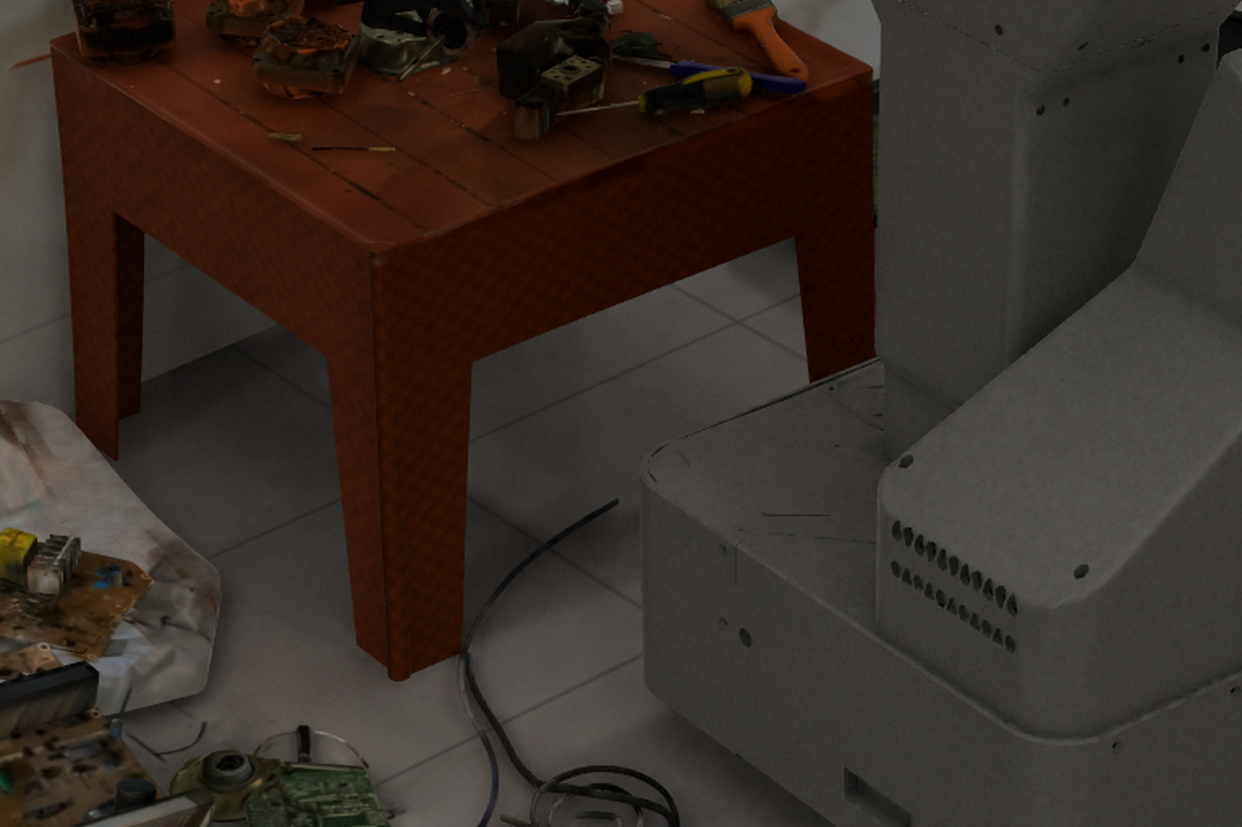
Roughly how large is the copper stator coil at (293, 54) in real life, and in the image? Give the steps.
Real size ≈ 7.9 cm
Opposite edges: (260, 40), (349, 78)
Apparent size = √((349 − 260)² + (78 − 40)²) = 97 px
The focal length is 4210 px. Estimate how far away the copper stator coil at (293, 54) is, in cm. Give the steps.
Depth = focal length × real size / apparent size = 4210 × 7.9 / 97 = 342.9 cm
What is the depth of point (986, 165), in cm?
290.5
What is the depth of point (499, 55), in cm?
335.6
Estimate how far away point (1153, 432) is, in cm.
281.0
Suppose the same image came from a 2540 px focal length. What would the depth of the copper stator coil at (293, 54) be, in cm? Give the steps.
Depth = focal length × real size / apparent size = 2540 × 7.9 / 97 = 206.9 cm
